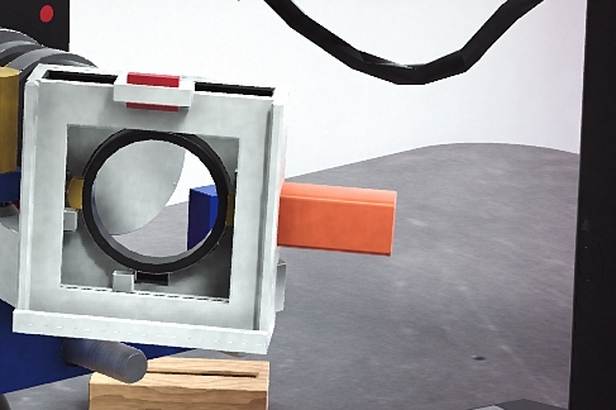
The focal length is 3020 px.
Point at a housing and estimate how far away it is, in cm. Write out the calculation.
Position in the image: (22, 246)
Edges: (20, 197), (393, 228)
Size in pixels = √((393 − 20)² + (228 − 197)²) = 374 px
Actual size ≈ 11.7 cm
Depth = focal length × actual size / size in pixels = 3020 × 11.7 / 374 = 94.5 cm
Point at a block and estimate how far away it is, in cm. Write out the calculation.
Position in the image: (233, 405)
Edges: (88, 390), (268, 397)
Size in pixels = √((268 − 88)² + (397 − 390)²) = 180 px
Actual size ≈ 7.3 cm
Depth = focal length × actual size / size in pixels = 3020 × 7.3 / 180 = 122.5 cm
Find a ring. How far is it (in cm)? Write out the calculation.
Position in the image: (153, 272)
Edges: (102, 251), (208, 145)
Size in pixels = √((208 − 102)² + (251 − 145)²) = 150 px
Actual size ≈ 4.9 cm
Depth = focal length × actual size / size in pixels = 3020 × 4.9 / 150 = 98.7 cm
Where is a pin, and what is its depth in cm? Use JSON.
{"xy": [3, 127], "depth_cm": 96.9}
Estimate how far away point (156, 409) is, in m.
1.221
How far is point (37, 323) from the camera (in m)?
0.949
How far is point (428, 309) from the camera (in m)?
1.405
